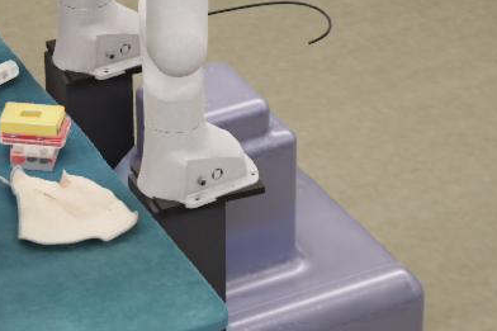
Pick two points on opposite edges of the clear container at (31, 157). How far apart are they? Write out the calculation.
Physical span ≈ 8.2 cm
Endpoints: (11, 156), (54, 159)
Span in pixels = √((54 − 11)² + (159 − 156)²) = 43 px
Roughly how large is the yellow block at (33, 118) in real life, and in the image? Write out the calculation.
Physical span ≈ 11.9 cm
Endpoints: (0, 116), (63, 121)
Span in pixels = √((63 − 0)² + (121 − 116)²) = 63 px
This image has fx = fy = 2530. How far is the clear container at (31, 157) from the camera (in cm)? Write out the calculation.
Depth = focal length × physical span ÷ span in pixels = 2530 × 8.2 ÷ 43 = 482.5 cm
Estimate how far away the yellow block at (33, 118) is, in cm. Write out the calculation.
Depth = focal length × physical span ÷ span in pixels = 2530 × 11.9 ÷ 63 = 477.9 cm
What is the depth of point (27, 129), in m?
4.739
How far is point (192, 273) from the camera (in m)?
4.437
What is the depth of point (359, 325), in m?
4.971
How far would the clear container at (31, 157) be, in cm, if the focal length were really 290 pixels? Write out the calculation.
Depth = focal length × physical span ÷ span in pixels = 290 × 8.2 ÷ 43 = 55.3 cm
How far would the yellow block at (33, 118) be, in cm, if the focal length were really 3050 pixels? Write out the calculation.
Depth = focal length × physical span ÷ span in pixels = 3050 × 11.9 ÷ 63 = 576.1 cm
